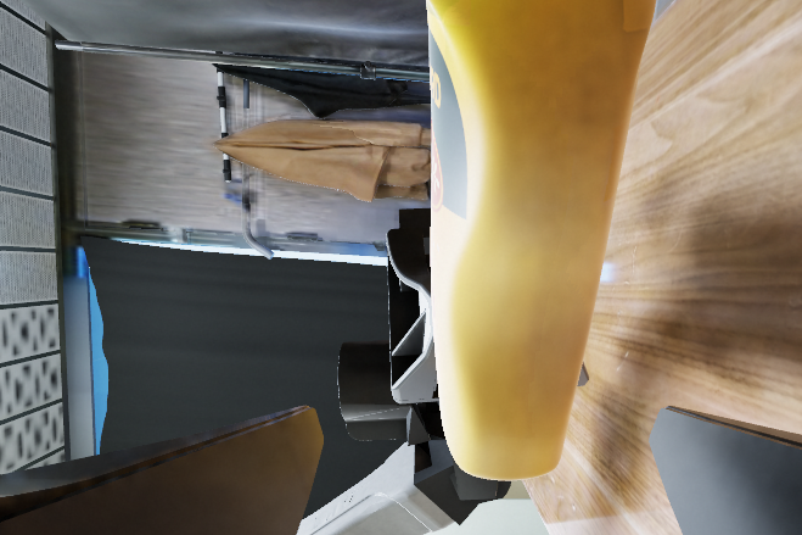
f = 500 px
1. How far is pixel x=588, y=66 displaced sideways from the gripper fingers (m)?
0.020m right
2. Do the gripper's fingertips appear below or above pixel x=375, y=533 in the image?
above
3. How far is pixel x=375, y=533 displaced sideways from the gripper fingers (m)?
0.078m left
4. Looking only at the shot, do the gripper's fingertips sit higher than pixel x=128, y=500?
yes
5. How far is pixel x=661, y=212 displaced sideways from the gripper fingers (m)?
0.123m right
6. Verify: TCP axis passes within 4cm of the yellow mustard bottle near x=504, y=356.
yes
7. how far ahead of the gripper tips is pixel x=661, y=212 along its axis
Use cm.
23.0cm
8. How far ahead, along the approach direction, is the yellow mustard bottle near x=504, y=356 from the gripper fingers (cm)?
3.9cm
